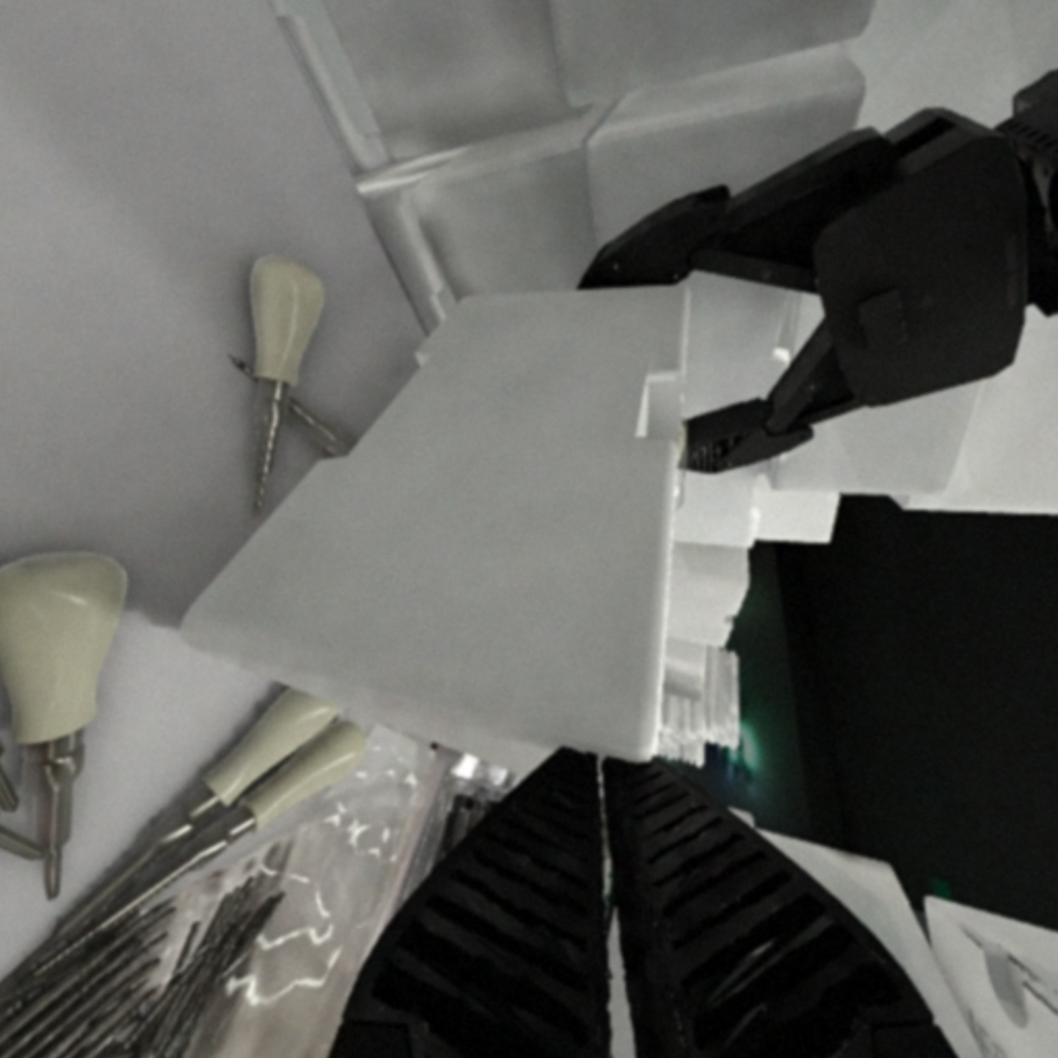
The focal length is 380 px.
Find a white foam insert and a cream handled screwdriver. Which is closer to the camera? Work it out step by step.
White foam insert: pixel (506, 529), depth ≈ 8.8 cm
Cream handled screwdriver: pixel (278, 725), depth ≈ 15.3 cm
Compare the depths: 8.8 < 15.3
Closer to the camera: white foam insert
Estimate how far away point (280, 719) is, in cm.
15.5
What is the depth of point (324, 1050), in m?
0.172
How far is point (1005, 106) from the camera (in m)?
0.183
